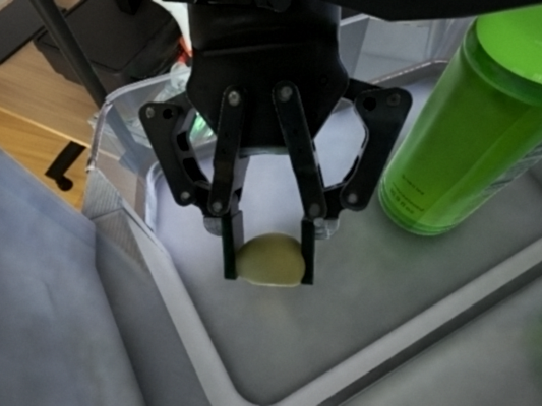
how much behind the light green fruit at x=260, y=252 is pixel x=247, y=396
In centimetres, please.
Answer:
Approx. 3.8 centimetres.
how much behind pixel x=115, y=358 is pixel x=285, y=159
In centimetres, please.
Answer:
Approx. 17.4 centimetres.
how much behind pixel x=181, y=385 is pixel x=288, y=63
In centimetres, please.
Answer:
Approx. 2.4 centimetres.
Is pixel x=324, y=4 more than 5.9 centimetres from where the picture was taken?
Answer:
Yes.
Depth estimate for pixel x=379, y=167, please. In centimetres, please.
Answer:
Approx. 15.1 centimetres.
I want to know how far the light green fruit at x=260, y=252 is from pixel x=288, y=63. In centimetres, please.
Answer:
Approx. 9.5 centimetres.
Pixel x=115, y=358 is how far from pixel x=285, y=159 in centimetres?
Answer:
Approx. 21.3 centimetres.
